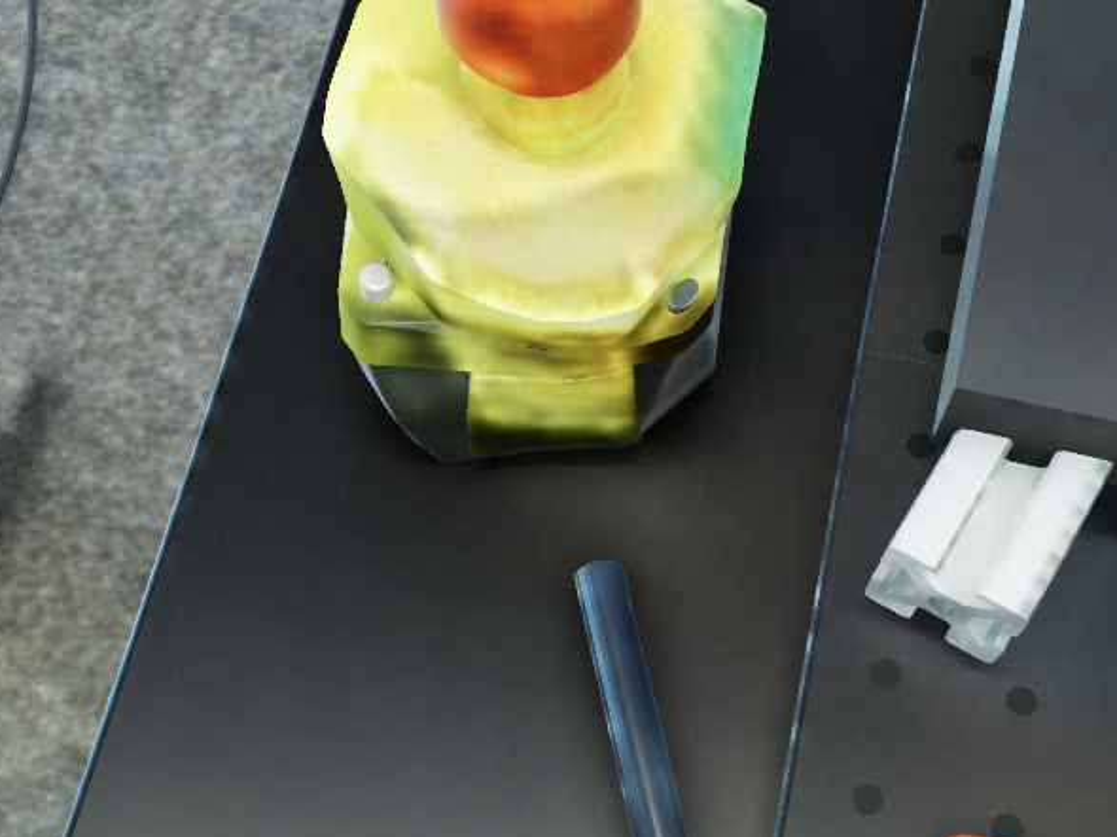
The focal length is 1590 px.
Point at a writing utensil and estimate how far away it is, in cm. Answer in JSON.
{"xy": [620, 641], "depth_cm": 31.2}
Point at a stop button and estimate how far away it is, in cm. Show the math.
Position in the image: (489, 175)
Endpoints: (345, 231), (730, 231)
Size in pixels = 730 − 345 = 385 px
Real size ≈ 7.4 cm
Depth = focal length × real size / size in pixels = 1590 × 7.4 / 385 = 30.6 cm
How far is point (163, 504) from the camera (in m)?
1.191
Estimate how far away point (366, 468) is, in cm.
34.1
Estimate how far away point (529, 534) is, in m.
0.333
